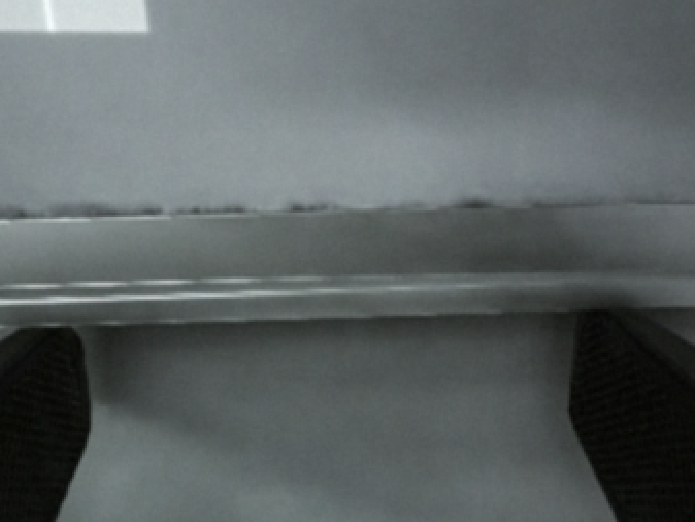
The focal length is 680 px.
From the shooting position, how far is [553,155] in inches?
4.09

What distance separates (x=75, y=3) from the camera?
3.82 inches

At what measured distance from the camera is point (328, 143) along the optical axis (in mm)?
103

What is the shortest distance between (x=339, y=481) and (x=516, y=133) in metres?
0.08

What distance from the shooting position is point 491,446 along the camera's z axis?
0.449 feet

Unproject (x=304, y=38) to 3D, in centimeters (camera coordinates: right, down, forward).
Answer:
(-0.6, -3.1, 9.9)

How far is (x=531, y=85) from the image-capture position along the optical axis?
10.1cm

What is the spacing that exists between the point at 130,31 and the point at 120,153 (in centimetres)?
1.7

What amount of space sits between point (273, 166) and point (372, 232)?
0.059 ft

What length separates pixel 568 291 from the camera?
4.20 inches

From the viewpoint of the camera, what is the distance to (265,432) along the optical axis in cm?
13.5

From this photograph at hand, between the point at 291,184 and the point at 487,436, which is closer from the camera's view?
the point at 291,184

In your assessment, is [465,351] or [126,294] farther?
[465,351]

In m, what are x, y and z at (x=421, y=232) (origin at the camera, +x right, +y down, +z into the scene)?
(0.012, -0.004, 0.107)

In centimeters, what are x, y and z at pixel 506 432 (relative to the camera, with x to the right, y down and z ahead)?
(3.3, 3.6, 13.6)

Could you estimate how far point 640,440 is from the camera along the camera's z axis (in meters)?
0.10

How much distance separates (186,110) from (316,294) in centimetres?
3.3

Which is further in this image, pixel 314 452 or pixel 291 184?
pixel 314 452

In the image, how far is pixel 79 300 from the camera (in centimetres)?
10.6

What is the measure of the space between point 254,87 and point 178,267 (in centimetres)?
3.0
